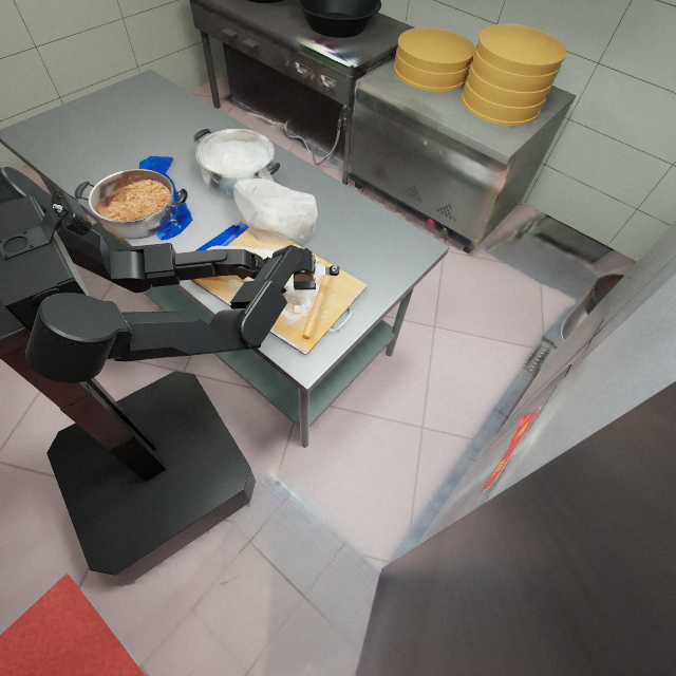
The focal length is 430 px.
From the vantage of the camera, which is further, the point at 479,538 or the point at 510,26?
the point at 510,26

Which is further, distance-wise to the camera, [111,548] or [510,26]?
[510,26]

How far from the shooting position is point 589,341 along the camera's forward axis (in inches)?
52.80

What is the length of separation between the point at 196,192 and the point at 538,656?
1.718 meters

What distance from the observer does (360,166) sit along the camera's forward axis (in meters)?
2.749

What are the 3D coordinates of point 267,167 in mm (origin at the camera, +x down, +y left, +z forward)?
(-662, 273, 1663)

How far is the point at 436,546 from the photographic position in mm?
940

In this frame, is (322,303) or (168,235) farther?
(168,235)

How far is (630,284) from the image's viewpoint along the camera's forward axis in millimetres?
1369

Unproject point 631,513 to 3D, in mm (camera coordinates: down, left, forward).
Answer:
(142, -237, 347)

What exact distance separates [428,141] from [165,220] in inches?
58.76

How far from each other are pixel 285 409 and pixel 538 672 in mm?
1475

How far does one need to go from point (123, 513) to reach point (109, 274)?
893 millimetres

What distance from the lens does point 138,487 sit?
1.581m

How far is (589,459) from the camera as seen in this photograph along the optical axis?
43.2 cm

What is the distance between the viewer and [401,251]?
157.9 centimetres

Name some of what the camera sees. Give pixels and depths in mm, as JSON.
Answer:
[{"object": "wooden rolling pin", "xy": [307, 334], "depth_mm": 1307}, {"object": "grey steel machine", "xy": [401, 158], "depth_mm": 2500}, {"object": "crumpled blue rag", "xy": [182, 220], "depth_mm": 1575}, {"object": "steel pot", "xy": [100, 188], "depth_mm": 1559}, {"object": "translucent plastic bag", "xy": [290, 211], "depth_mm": 1403}]

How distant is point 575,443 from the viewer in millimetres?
687
